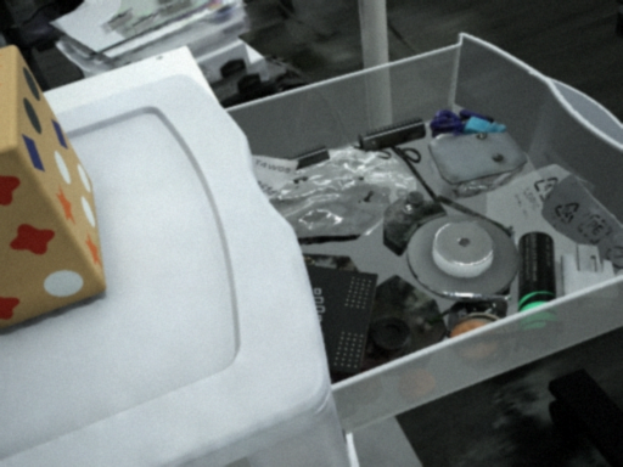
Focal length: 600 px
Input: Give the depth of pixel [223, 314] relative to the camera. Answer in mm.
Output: roughly 175 mm
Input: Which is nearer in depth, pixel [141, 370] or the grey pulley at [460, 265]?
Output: pixel [141, 370]
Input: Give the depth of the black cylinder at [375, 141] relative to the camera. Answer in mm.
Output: roughly 303 mm
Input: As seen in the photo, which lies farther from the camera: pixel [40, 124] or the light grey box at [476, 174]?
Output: the light grey box at [476, 174]
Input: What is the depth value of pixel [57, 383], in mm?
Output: roughly 167 mm
